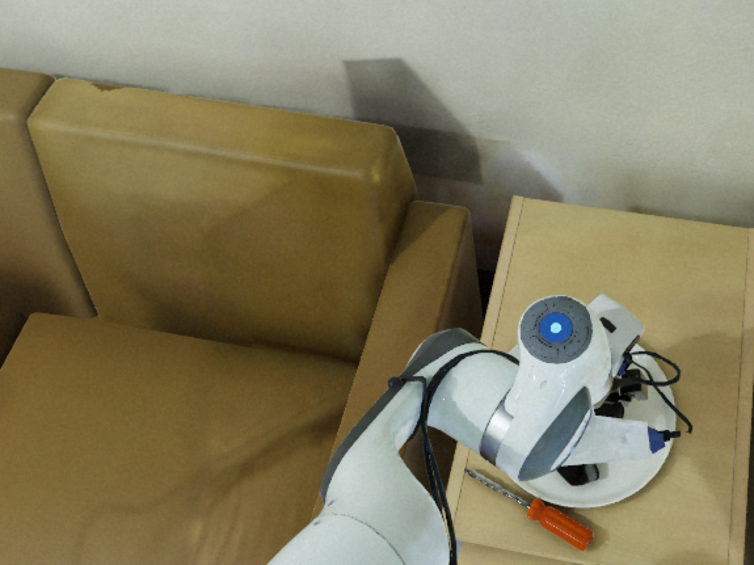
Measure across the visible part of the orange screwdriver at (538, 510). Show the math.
Actual size ≈ 18.3 cm
Edges: (470, 469), (589, 542)
Apparent size = √((589 − 470)² + (542 − 469)²) = 140 px
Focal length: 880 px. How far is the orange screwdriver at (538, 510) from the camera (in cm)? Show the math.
Depth = focal length × actual size / apparent size = 880 × 18.3 / 140 = 115.0 cm
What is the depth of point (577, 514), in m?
1.17
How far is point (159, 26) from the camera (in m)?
1.54
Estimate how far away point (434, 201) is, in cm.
185.1
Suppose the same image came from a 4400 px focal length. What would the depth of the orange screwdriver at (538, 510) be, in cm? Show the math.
Depth = focal length × actual size / apparent size = 4400 × 18.3 / 140 = 575.1 cm
